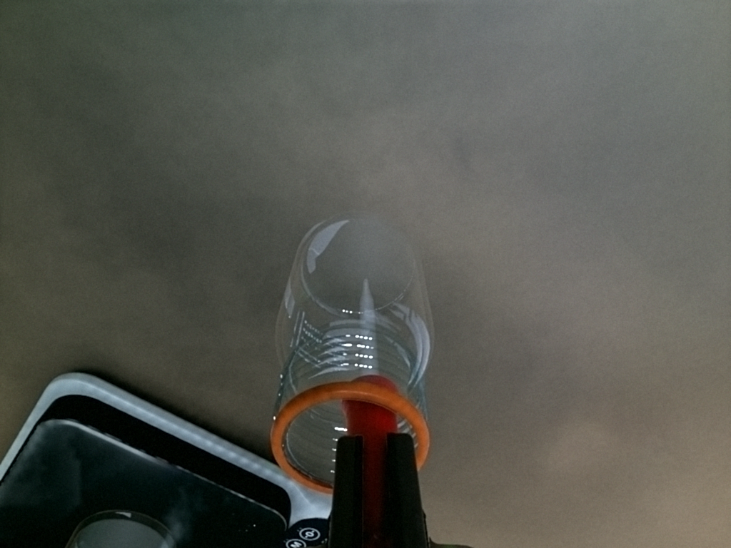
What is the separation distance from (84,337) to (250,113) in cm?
14.4

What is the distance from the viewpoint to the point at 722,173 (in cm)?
18.8

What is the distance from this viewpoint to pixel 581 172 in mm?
189

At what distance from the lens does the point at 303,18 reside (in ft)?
0.532

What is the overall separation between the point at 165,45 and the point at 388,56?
80mm

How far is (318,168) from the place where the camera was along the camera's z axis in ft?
0.620

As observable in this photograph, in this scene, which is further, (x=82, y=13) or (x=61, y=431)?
(x=61, y=431)

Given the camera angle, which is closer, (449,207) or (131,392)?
(449,207)

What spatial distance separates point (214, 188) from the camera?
19.3cm

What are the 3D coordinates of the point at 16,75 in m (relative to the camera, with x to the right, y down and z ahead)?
(-0.128, -0.073, 0.172)

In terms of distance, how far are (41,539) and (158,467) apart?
0.102 m

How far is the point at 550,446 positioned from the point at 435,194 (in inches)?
6.72

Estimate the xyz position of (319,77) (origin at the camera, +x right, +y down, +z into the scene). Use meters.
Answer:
(-0.017, -0.072, 0.172)

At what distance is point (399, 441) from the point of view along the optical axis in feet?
0.354

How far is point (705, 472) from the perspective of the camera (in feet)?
0.917

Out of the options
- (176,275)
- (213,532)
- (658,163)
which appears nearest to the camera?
(658,163)

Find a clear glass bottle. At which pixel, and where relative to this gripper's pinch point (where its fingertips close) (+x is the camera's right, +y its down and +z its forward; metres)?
[368,272], offset (-0.001, -0.047, 0.033)

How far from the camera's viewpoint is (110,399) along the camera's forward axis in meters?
0.232
